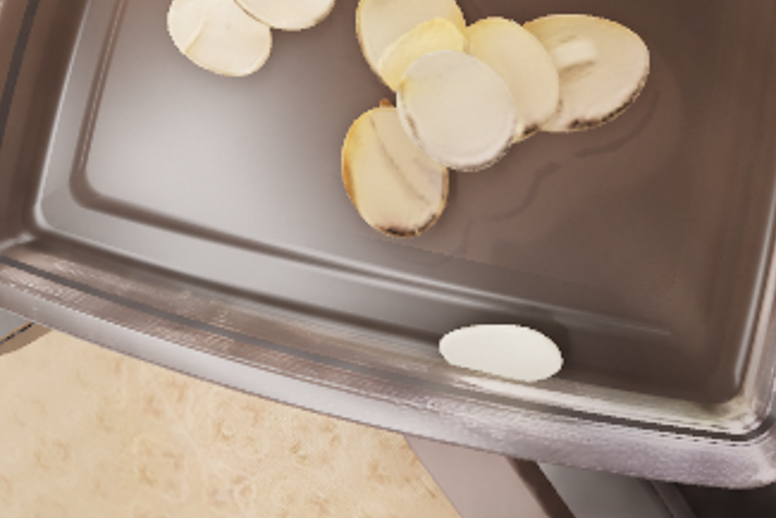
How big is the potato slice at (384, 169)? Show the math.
Actual size ≈ 4.6 cm
Edge pixels: (350, 129), (431, 225)
Size in the image = √((431 − 350)² + (225 − 129)²) = 126 px
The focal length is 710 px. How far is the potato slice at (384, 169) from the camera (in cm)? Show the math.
Depth = focal length × actual size ÷ size in the image = 710 × 4.6 ÷ 126 = 25.9 cm
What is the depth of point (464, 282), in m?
0.258
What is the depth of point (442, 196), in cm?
25.1
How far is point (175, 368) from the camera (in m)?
0.219
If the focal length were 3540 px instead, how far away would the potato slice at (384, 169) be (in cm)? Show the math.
Depth = focal length × actual size ÷ size in the image = 3540 × 4.6 ÷ 126 = 129.2 cm
